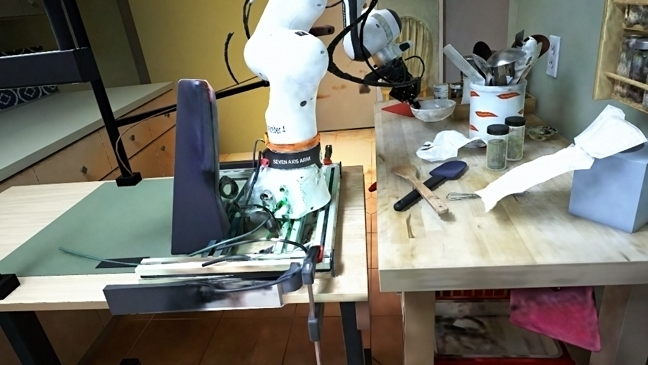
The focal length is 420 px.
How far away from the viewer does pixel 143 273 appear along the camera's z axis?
0.821m

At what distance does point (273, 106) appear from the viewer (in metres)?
0.863

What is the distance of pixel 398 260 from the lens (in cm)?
73.9

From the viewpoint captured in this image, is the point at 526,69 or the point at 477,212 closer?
the point at 477,212

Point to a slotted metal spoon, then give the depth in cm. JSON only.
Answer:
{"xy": [485, 70], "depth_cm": 106.3}

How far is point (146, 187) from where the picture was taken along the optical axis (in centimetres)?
129.5

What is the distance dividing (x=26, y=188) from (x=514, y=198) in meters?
1.489

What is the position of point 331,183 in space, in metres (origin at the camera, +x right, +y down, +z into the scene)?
(0.020, 0.003, 1.121)

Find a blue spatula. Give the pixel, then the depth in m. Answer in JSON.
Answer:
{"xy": [445, 173], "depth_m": 1.016}

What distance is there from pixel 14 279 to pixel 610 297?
3.994 feet

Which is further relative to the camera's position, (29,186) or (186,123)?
(29,186)

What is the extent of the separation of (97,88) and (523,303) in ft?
3.981

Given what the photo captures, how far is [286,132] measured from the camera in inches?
34.87

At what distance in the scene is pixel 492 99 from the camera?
108.9 cm

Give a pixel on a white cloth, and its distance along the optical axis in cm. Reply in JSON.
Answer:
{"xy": [615, 130], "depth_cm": 70.9}

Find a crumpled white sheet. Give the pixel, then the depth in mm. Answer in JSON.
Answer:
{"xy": [440, 146], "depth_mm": 1149}

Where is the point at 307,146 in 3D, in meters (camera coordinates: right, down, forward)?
(-0.035, -0.079, 0.906)

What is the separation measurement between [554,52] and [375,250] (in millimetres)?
1445

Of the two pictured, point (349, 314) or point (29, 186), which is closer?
point (349, 314)

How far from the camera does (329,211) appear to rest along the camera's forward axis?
0.962 meters

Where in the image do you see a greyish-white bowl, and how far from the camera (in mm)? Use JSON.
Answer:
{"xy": [423, 113], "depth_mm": 1305}

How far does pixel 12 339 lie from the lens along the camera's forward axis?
1179 millimetres
